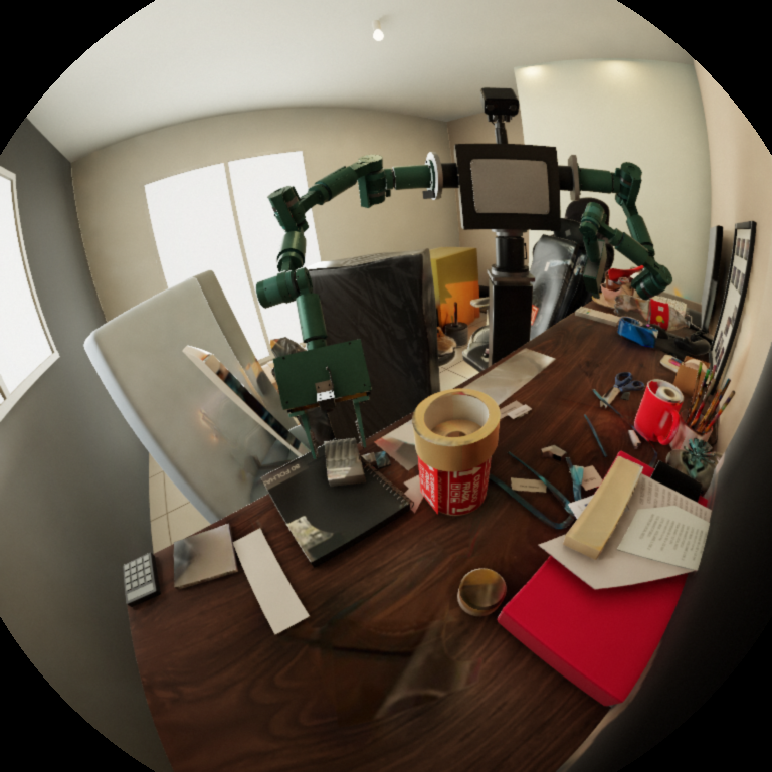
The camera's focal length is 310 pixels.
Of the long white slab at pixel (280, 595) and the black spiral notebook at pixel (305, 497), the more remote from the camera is the black spiral notebook.
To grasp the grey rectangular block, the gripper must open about 5.7 centimeters.
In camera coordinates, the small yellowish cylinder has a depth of 27.2 centimeters.
